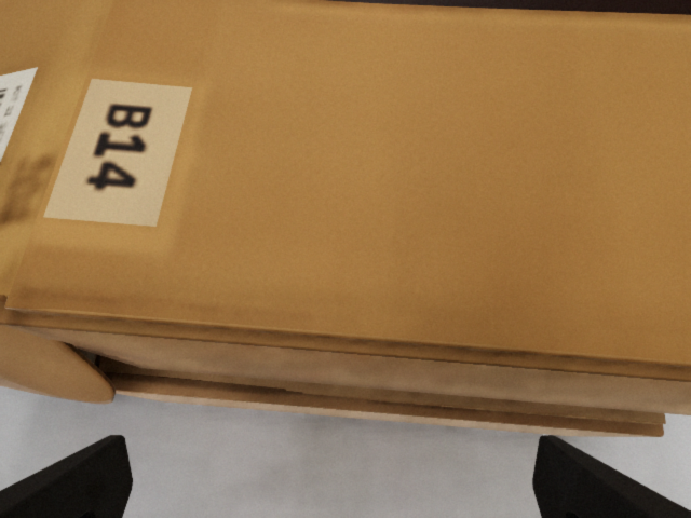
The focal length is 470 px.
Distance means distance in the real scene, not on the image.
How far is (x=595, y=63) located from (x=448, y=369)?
89 mm

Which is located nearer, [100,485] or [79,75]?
[100,485]

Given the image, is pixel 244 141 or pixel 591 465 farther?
pixel 244 141

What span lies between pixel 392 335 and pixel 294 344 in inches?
0.82

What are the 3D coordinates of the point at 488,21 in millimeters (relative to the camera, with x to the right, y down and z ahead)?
(40, -66, 130)

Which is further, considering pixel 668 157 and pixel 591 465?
pixel 668 157

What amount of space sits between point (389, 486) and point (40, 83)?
207 millimetres

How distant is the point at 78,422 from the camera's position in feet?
0.748

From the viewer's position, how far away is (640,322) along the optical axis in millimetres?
98

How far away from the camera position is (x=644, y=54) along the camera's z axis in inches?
4.88

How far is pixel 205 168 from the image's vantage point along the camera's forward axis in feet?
0.369

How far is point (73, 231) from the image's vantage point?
10.6 cm

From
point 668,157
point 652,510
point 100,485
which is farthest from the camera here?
point 668,157

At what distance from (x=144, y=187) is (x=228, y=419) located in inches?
6.00

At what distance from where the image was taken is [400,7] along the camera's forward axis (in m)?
0.132

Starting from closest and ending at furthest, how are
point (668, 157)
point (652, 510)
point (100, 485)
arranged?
point (652, 510), point (100, 485), point (668, 157)

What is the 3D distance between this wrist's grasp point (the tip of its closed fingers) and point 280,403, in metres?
0.065

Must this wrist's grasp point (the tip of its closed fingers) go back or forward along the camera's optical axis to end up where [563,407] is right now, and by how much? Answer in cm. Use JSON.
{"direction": "forward", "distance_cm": 6.0}

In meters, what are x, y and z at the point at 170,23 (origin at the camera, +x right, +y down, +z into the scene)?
(-0.049, -0.065, 0.129)

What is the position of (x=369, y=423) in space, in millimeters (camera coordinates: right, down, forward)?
(12, 80, 228)

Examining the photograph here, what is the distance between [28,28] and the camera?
0.139 meters

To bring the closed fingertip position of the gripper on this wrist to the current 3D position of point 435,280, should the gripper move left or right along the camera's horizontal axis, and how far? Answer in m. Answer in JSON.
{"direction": "right", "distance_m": 0.022}

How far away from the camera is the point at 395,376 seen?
0.127 m

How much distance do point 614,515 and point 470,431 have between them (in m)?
0.161

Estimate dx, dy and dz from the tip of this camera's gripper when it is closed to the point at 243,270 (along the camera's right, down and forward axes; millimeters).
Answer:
(-20, -41, 0)

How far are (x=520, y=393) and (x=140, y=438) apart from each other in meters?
0.180

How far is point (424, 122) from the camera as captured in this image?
11.7 cm
